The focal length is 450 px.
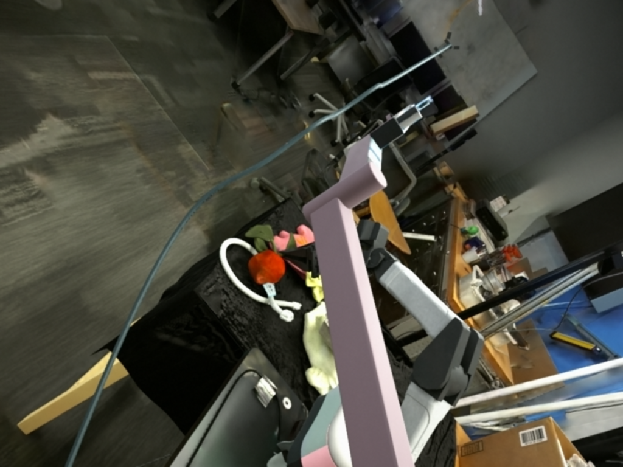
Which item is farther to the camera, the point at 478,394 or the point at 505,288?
the point at 505,288

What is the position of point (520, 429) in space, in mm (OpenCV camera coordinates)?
(635, 596, 1379)

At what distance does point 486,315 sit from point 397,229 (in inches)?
27.41

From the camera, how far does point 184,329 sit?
94.1cm

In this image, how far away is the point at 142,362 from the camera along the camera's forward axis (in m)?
1.008

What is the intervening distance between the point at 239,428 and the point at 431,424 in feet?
1.022

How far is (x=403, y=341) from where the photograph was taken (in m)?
1.455

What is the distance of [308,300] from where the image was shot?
1.209 metres

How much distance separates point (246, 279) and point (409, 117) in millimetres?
681

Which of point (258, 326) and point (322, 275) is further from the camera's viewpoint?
point (258, 326)

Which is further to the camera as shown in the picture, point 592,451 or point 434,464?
point 592,451

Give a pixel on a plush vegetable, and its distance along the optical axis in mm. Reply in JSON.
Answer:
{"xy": [274, 268], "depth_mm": 993}

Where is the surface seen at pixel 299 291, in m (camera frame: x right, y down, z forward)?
(-0.031, 0.153, 1.195)

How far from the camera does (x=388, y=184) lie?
101.27 inches

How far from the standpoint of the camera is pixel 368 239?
96.8cm

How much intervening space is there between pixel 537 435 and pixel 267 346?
900 mm

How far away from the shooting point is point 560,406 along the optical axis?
178.8 cm

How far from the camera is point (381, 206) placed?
2.495 meters
